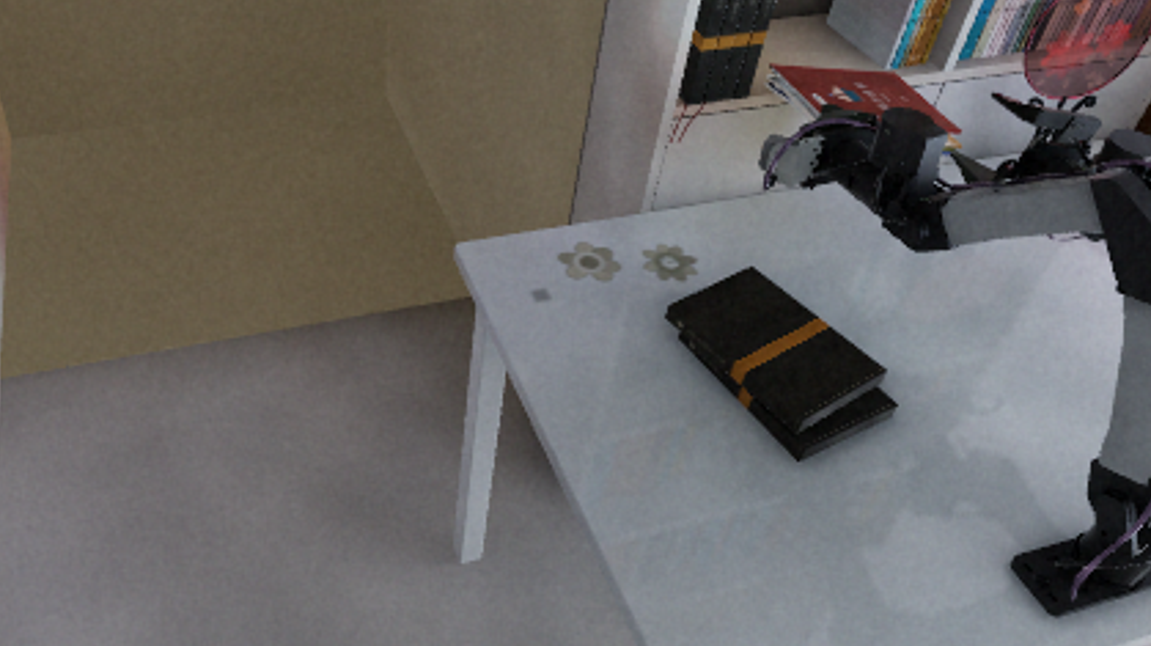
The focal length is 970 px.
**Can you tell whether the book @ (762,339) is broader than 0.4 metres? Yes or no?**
no

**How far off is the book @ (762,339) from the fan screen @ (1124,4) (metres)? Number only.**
0.81

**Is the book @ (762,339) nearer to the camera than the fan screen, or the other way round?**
book

